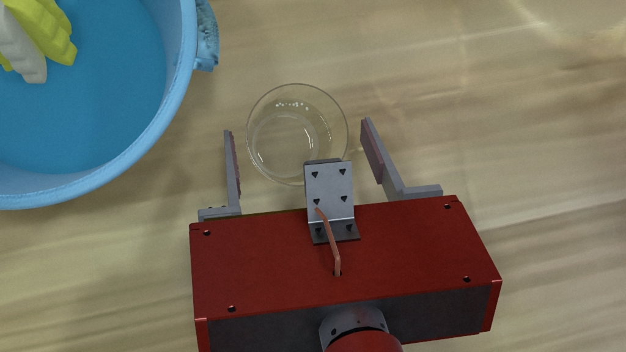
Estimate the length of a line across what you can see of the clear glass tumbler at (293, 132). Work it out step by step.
Real span ≈ 7.7 cm
Edge pixels: (251, 162), (338, 103)
Apparent span = √((338 − 251)² + (162 − 103)²) = 105 px
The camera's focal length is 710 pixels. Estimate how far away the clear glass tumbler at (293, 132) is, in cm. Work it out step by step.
Depth = focal length × real span ÷ apparent span = 710 × 7.7 ÷ 105 = 52.1 cm
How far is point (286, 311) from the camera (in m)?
0.362
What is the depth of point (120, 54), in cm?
53.0
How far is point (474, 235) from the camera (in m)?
0.405
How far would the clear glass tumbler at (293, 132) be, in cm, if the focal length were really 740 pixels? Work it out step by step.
Depth = focal length × real span ÷ apparent span = 740 × 7.7 ÷ 105 = 54.3 cm
